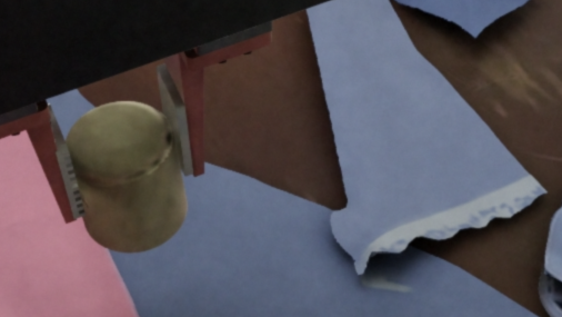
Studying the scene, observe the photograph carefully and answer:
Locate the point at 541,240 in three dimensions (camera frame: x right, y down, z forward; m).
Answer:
(0.107, 0.034, 0.548)

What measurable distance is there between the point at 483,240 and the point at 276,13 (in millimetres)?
205

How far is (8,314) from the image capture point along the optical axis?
50.4cm

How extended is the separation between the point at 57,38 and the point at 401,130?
0.833 feet

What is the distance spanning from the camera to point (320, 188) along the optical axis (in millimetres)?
559

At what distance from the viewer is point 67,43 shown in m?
0.347

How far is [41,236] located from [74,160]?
0.360 feet

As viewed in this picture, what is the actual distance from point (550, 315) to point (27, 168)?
8.69 inches

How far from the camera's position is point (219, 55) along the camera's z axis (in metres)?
0.383

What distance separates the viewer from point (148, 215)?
436 millimetres

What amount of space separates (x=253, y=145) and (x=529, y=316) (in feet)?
0.452

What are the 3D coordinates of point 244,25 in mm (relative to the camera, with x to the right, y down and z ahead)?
(-10, -37, 372)

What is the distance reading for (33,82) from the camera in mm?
354

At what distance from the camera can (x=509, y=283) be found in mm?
533

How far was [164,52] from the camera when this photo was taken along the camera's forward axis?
1.205 ft

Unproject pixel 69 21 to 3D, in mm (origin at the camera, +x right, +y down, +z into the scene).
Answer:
(-55, -35, 341)

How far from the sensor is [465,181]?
0.562 meters
